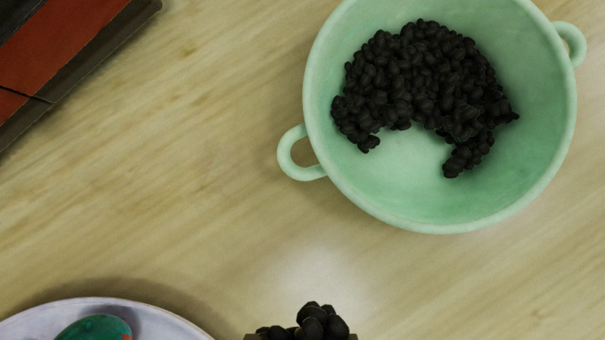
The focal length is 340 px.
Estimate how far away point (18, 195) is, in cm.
24.3
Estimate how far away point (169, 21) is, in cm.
25.2
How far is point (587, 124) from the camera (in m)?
0.242
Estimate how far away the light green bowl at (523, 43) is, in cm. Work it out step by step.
Real size ≈ 15.4 cm
Opposite edges: (309, 55), (570, 143)
Size in pixels = sqrt((570 - 309)^2 + (143 - 55)^2) = 275 px
Distance from the camera = focal length * real size / size in pixels = 340 * 15.4 / 275 = 19.0 cm
